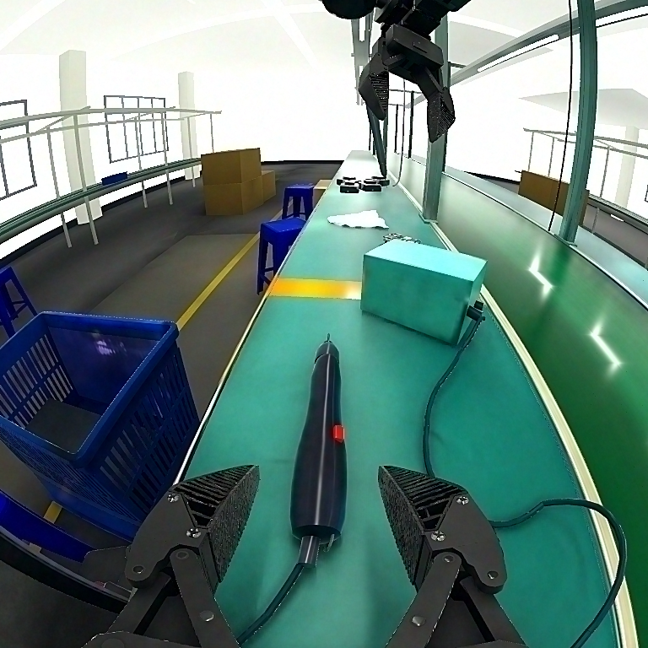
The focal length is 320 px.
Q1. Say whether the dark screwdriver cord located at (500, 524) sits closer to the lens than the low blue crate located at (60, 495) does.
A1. Yes

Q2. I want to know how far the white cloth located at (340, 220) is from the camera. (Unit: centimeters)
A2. 84.5

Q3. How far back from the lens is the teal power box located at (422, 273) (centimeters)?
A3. 37.3

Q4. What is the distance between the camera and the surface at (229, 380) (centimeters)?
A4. 34.0

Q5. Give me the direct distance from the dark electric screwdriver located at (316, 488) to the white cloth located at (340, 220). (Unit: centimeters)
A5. 76.3

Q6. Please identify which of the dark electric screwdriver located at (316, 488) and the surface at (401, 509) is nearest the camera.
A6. surface at (401, 509)

